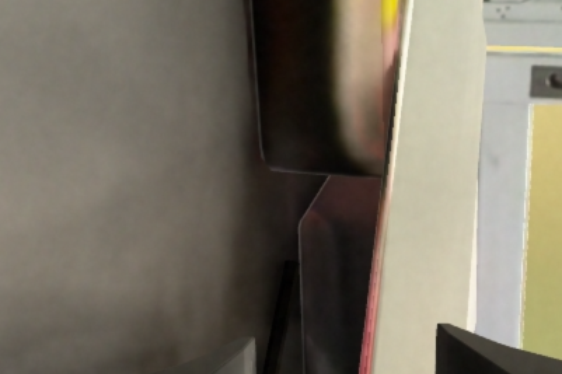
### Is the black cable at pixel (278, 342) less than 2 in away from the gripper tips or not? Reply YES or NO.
NO.

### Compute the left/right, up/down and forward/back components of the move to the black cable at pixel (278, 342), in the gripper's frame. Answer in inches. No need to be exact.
1 left, 1 down and 2 forward

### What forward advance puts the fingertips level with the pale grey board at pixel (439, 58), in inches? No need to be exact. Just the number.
4

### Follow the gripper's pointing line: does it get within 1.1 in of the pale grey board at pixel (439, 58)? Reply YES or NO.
NO.

